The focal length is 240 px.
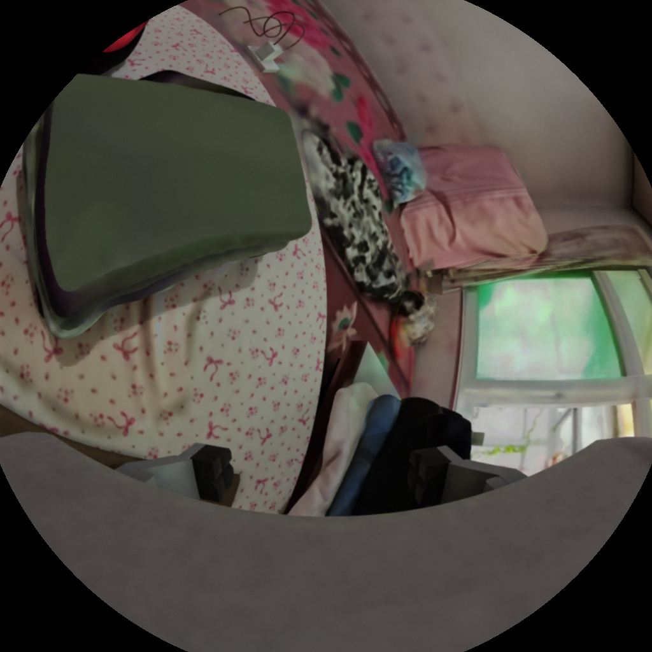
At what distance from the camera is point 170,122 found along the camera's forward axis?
0.110 meters

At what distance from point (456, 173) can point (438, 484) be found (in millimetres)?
1567

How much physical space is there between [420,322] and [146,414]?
0.868m

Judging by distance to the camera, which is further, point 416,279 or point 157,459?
point 416,279

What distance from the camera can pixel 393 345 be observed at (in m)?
0.864

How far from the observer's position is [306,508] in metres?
0.301

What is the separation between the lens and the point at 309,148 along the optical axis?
494 mm

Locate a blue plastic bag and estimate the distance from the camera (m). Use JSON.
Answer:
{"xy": [404, 159], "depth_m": 0.845}

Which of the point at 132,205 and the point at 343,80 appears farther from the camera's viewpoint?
the point at 343,80

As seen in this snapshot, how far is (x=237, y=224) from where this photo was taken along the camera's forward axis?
175mm

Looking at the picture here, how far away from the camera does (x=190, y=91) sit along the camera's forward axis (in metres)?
0.113

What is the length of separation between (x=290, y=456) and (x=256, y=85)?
68.1cm

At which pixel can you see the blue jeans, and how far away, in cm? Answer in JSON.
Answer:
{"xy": [359, 477], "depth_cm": 33.2}

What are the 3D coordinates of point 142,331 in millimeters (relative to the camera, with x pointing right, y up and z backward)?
(-186, -5, -199)

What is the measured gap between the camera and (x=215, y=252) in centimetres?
18.3

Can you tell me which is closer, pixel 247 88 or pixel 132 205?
pixel 132 205

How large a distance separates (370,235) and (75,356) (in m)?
0.742

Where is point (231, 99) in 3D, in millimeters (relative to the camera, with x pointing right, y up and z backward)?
(-90, 215, -148)

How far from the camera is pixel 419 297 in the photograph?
0.912m
